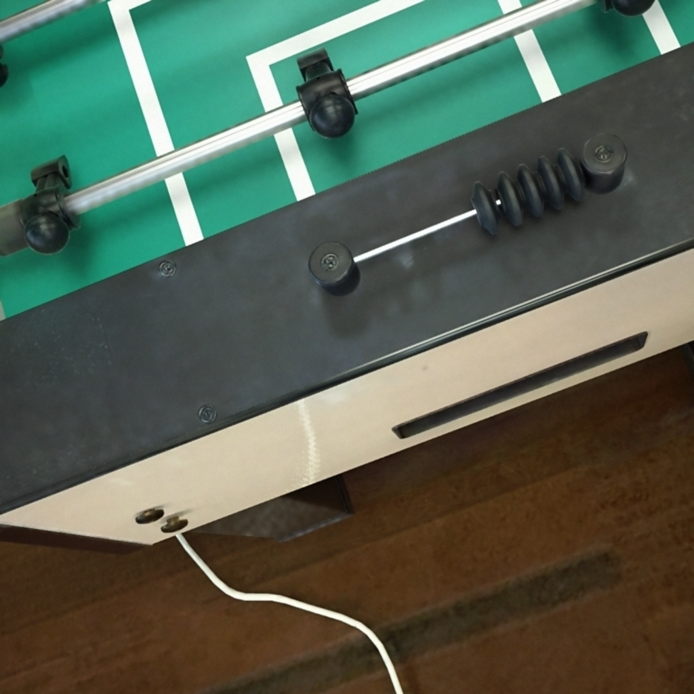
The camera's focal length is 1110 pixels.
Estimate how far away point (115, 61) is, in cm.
86.5
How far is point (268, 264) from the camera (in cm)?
67.8
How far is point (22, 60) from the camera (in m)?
0.88
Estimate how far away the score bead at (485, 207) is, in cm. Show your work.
Actual size ≈ 3.2 cm
Endpoints: (476, 181), (495, 233)
Size in pixels = √((495 − 476)² + (233 − 181)²) = 55 px
Distance from the camera = focal length × actual size / size in pixels = 1110 × 3.2 / 55 = 64.6 cm
